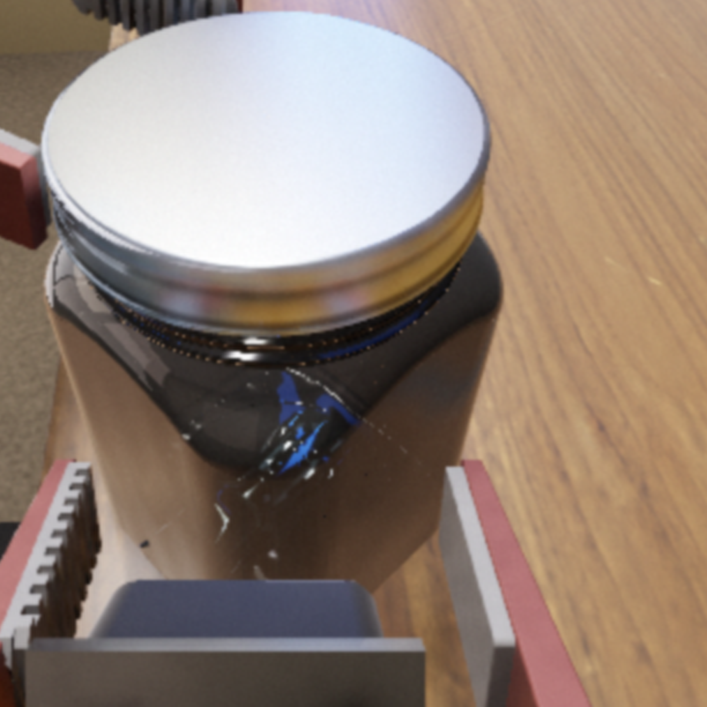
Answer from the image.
> Which is nearer to us in this shot, the spot at (389, 655) or the silver jar lid seen at (179, 225)? Tell me briefly.
Looks like the spot at (389, 655).
> Say whether the spot at (604, 49) is located less than 90 centimeters from the camera that shot this. Write 1 for yes and 0 for no.
1
> Which of these is closer to the viewer: the spot at (460, 544) or the spot at (599, 322)? Tell me briefly.
The spot at (460, 544).
> i need the depth for the spot at (128, 618)
Tell me briefly.
6.4 centimeters.
> In this picture, how far from the camera is the spot at (38, 130)? Tell me briefly.
It's roughly 180.9 centimeters from the lens.
